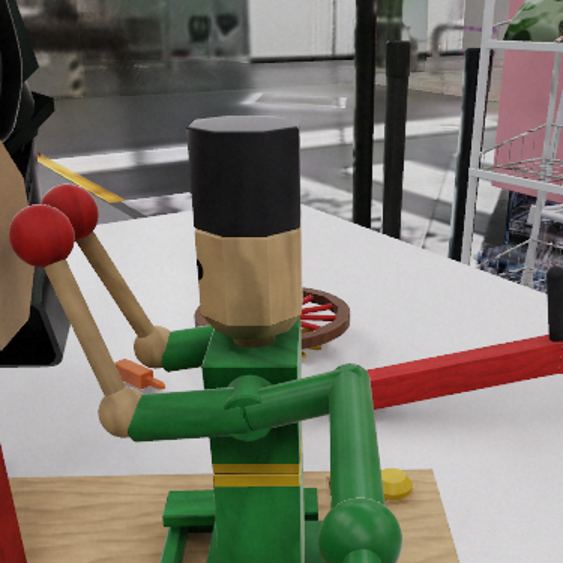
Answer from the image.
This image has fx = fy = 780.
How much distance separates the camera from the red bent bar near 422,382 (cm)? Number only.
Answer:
41.0
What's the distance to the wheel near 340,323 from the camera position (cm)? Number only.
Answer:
48.2
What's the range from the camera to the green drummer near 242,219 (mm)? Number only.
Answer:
101
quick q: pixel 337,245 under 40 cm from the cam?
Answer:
No
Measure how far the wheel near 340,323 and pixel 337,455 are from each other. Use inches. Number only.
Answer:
15.8
